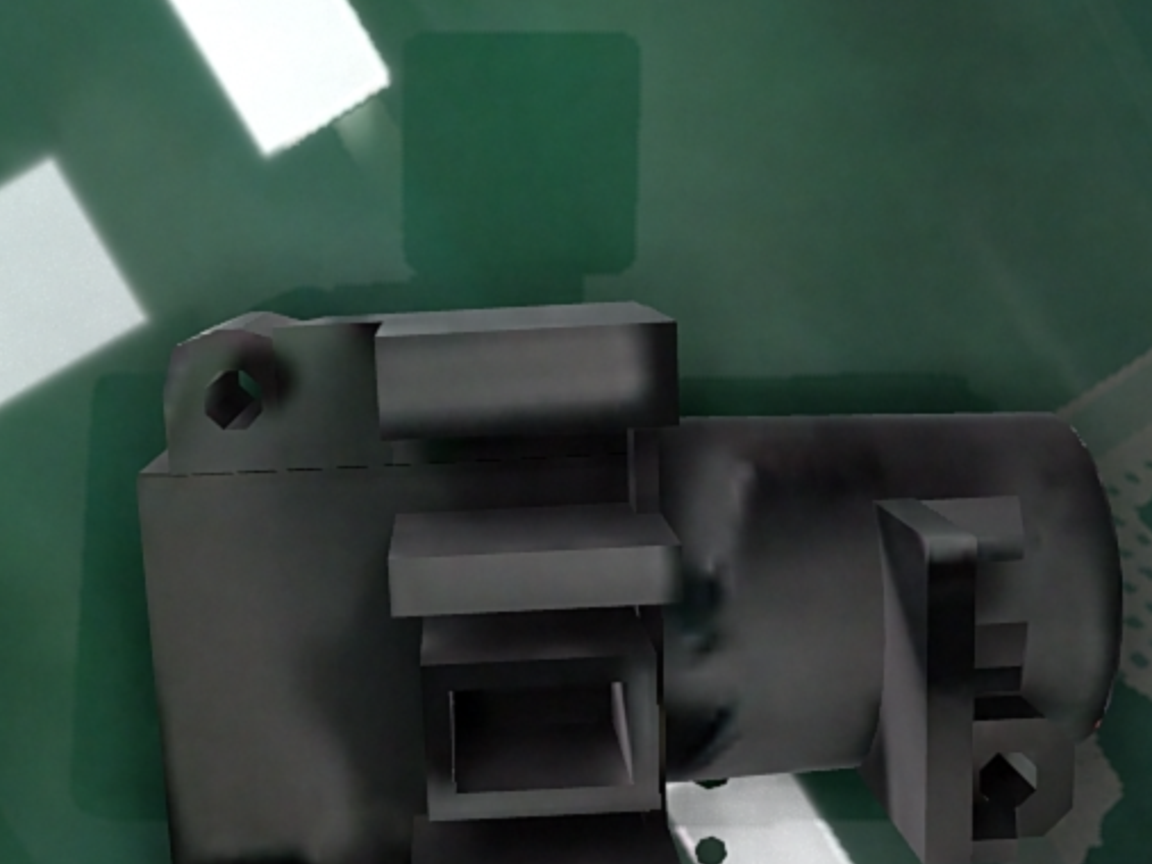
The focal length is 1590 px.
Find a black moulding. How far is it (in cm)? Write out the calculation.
Pixel: (478, 628)
Opposite edges: (161, 763), (1117, 675)
Size in the image = √((1117 - 161)² + (763 - 675)²) = 960 px
True size ≈ 6.8 cm
Depth = focal length × true size / size in the image = 1590 × 6.8 / 960 = 11.3 cm
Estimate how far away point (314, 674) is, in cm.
11.2
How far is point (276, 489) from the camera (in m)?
0.109
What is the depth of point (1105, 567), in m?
0.112
